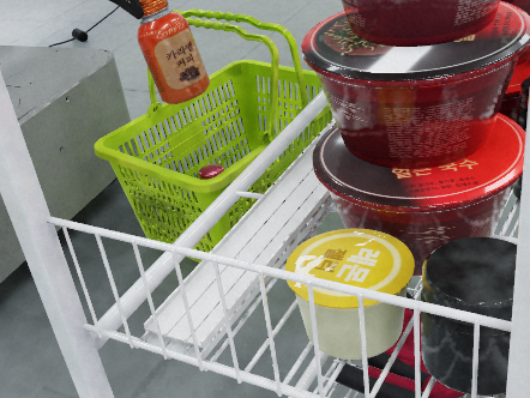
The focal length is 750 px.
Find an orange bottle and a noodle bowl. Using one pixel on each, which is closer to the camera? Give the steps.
Orange bottle: pixel (163, 37), depth ≈ 89.3 cm
Noodle bowl: pixel (456, 85), depth ≈ 37.8 cm
Comparison: 37.8 < 89.3
Closer to the camera: noodle bowl
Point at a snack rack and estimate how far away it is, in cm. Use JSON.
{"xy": [66, 309], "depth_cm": 41.8}
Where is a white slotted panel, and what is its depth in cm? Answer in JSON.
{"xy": [303, 229], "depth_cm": 50.0}
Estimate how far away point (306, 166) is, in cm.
56.4
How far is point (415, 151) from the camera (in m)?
0.411
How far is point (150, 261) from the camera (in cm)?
117.0
